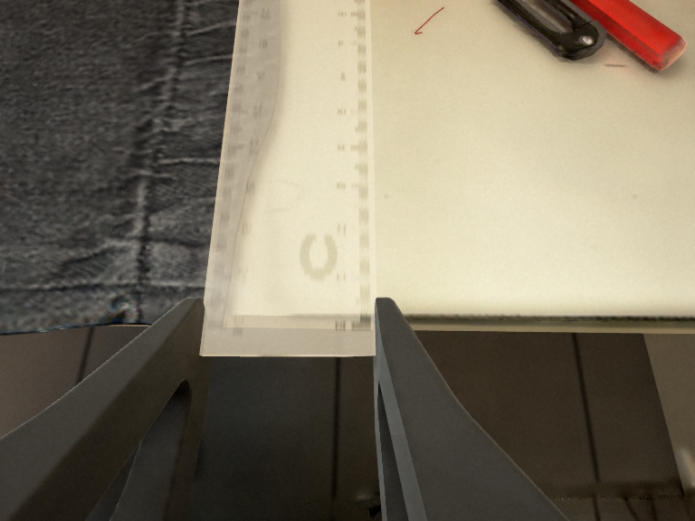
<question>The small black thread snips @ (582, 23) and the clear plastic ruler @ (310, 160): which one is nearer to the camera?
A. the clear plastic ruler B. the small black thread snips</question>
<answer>A</answer>
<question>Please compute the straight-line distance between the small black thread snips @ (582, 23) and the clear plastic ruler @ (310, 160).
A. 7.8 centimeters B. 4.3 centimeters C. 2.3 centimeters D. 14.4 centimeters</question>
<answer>D</answer>
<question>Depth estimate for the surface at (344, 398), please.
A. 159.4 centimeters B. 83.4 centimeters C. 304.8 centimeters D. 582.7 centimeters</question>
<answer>B</answer>
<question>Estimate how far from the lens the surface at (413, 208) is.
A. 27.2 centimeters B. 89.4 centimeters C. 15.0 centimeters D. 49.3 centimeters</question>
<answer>C</answer>
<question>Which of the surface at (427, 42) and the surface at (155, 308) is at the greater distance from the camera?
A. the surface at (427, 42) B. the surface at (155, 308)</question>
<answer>A</answer>
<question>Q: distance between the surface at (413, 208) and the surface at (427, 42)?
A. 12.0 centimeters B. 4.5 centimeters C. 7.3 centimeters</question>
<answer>C</answer>
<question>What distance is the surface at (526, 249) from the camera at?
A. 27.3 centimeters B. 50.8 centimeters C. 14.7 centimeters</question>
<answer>C</answer>
